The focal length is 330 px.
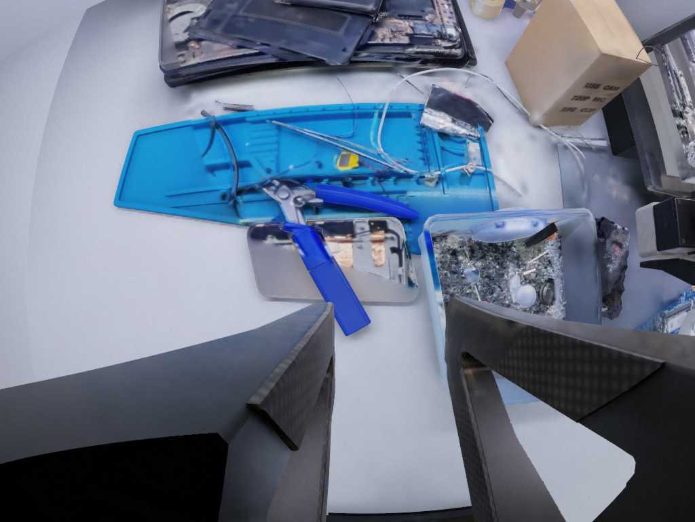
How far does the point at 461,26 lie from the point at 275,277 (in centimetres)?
32.5

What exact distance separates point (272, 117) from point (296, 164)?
0.06 m

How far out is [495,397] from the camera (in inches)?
2.41

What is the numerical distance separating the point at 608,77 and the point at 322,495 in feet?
1.11

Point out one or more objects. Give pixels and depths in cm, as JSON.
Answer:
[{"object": "brown cardboard box", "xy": [560, 71], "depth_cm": 21.9}, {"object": "blue handled pliers", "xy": [311, 250], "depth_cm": 26.4}, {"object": "light blue plastic tray", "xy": [576, 270], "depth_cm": 25.4}, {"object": "dark cover plate", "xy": [324, 43], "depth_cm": 25.1}, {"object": "foil packet", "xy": [442, 104], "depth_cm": 28.2}]

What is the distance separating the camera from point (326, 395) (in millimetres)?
63

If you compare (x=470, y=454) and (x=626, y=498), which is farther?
(x=470, y=454)

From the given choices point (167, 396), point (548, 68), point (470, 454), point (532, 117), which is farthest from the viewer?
point (532, 117)

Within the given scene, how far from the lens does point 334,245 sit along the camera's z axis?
10.82 inches

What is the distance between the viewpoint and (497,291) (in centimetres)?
27.0

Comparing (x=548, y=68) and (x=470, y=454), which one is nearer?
(x=470, y=454)

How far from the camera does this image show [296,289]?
10.79 inches

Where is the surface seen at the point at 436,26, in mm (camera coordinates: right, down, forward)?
(85, -225, 259)

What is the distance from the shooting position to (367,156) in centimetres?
27.8

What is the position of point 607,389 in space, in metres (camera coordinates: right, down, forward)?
(0.026, 0.013, 0.025)

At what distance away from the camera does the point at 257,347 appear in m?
0.03

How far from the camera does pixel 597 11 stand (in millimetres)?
169

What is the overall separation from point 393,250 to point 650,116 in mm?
336
